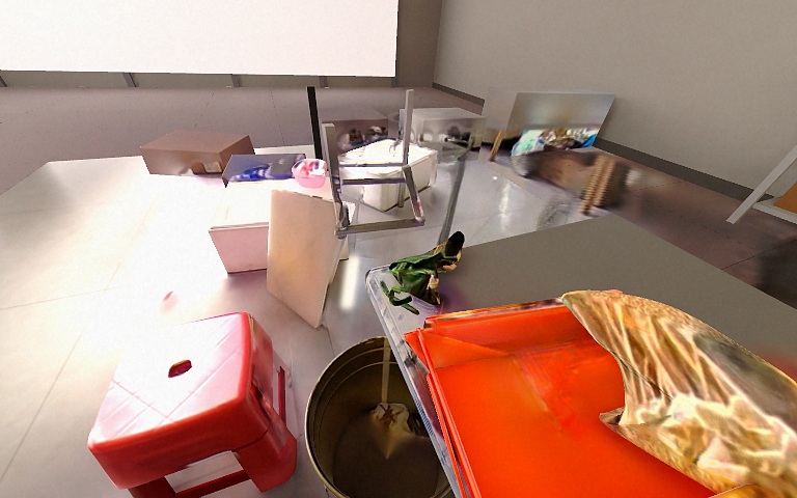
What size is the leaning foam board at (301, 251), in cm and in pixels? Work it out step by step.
Real size ≈ 44.4 cm
Edges: (290, 308), (313, 195)
Apparent size = sqrt((313 - 290)^2 + (308 - 195)^2) = 115 px
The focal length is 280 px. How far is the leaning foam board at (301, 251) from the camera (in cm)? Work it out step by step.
Depth = focal length * real size / apparent size = 280 * 44.4 / 115 = 108.1 cm
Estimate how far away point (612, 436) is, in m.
0.301
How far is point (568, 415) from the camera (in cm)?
31.5
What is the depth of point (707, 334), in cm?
26.6
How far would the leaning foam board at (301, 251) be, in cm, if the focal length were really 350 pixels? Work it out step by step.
Depth = focal length * real size / apparent size = 350 * 44.4 / 115 = 135.1 cm
